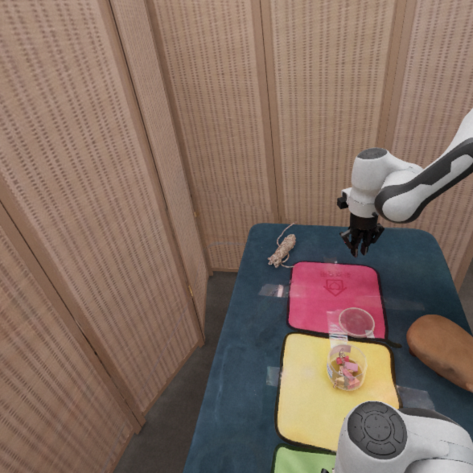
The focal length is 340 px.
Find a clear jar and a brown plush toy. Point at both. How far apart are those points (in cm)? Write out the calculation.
Clear jar: at (356, 379), depth ≈ 81.8 cm
Brown plush toy: at (448, 361), depth ≈ 79.6 cm
Gap across the image ≈ 21.3 cm
Depth gap = 81.8 − 79.6 = 2.2 cm
Distance = √(gap across the image² + depth gap²) = √(21.3² + 2.2²) = 21.4 cm
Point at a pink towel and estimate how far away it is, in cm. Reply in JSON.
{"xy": [321, 287], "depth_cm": 112.5}
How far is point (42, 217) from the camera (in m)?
0.933
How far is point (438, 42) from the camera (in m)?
1.306
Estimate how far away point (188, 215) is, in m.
1.817
